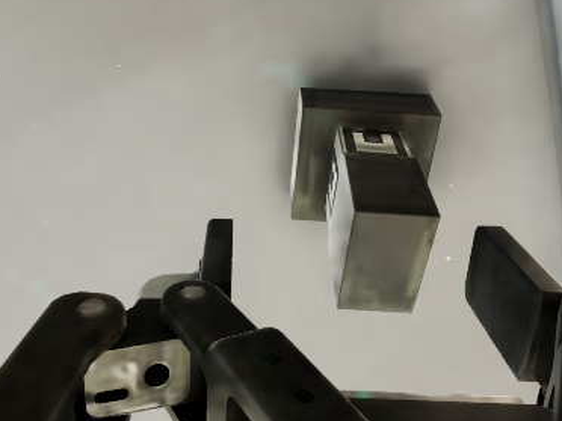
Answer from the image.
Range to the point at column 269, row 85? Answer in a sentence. The point at column 269, row 85 appears at a camera distance of 7.7 inches.
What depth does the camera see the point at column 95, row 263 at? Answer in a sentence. Along the camera's viewing axis, the point at column 95, row 263 is 9.3 inches out.
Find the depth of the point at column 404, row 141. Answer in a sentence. The point at column 404, row 141 is at a depth of 7.3 inches.
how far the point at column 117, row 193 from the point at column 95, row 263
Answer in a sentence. The point at column 117, row 193 and the point at column 95, row 263 sit about 1.4 inches from each other.
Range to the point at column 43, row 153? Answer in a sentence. The point at column 43, row 153 is at a depth of 8.2 inches.
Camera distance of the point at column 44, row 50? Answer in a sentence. The estimated depth of the point at column 44, row 50 from the camera is 7.4 inches.
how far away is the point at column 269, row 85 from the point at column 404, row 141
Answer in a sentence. Going straight from the point at column 404, row 141 to the point at column 269, row 85 covers 1.8 inches.
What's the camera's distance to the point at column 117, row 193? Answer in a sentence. In camera coordinates, the point at column 117, row 193 has a depth of 8.6 inches.
